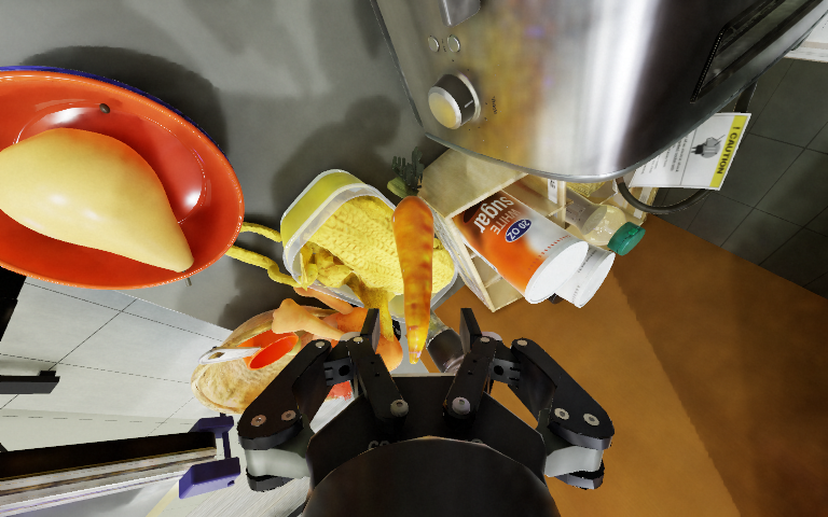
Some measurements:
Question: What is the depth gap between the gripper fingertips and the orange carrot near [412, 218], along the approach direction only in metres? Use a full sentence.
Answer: Projected onto the approach axis, the distance from the fingertips to the orange carrot comes to 0.062 meters.

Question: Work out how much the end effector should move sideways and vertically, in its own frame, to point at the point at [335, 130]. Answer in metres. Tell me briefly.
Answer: Shift 0.078 meters to the left and 0.134 meters up.

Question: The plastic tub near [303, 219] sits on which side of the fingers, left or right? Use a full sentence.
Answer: In the photo, the plastic tub near [303, 219] is found to the left of the gripper.

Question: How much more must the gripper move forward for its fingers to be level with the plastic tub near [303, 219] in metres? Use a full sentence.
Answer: Ignoring sideways offset, the plastic tub near [303, 219] is ahead of the fingertips along the gripper's axis by 0.074 meters.

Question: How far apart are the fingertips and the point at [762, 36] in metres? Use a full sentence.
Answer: Right now, the point at [762, 36] is 0.259 meters from the gripper tips.

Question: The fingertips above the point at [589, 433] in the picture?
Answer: Yes.

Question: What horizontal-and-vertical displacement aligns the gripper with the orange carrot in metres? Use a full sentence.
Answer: For the TCP to aim directly at the orange carrot, the required in-plane correction is 0.005 meters to the left and 0.060 meters up.

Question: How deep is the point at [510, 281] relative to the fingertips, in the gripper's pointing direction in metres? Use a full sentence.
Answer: The along-axis distance from the fingertips to the point at [510, 281] works out to 0.089 meters.

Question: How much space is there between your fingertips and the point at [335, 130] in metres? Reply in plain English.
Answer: Straight-line range from the fingertips to the point at [335, 130]: 0.193 meters.

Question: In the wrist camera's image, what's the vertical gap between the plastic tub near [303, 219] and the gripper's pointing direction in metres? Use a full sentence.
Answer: Measured in the wrist cam image, the plastic tub near [303, 219]'s vertical distance from the end effector's aim line is 0.057 meters up.

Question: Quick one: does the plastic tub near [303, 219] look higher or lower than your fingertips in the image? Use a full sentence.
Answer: In the image, the plastic tub near [303, 219] appears higher than the fingertips.

